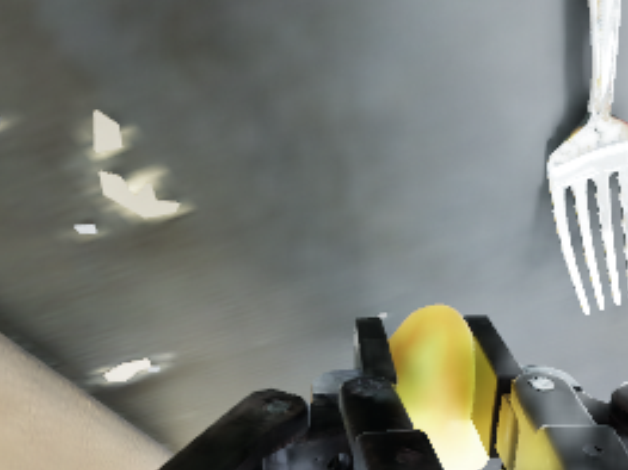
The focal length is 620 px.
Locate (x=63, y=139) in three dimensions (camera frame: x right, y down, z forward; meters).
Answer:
(-0.066, -0.023, 0.171)

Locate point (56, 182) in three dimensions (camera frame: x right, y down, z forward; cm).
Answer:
(-7.3, -1.3, 18.1)

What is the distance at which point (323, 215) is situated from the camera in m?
0.203

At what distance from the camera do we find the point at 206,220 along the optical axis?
0.199 meters

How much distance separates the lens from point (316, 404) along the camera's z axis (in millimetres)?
127

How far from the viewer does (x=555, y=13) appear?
0.161m

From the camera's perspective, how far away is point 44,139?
0.170m

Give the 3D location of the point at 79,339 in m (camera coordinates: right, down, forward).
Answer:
(-0.091, 0.043, 0.238)

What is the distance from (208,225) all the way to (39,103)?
59mm

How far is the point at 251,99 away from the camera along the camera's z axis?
16.9cm

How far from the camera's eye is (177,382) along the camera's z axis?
271 mm

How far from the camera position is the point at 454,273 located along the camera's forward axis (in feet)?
0.766

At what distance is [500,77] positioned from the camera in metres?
0.172
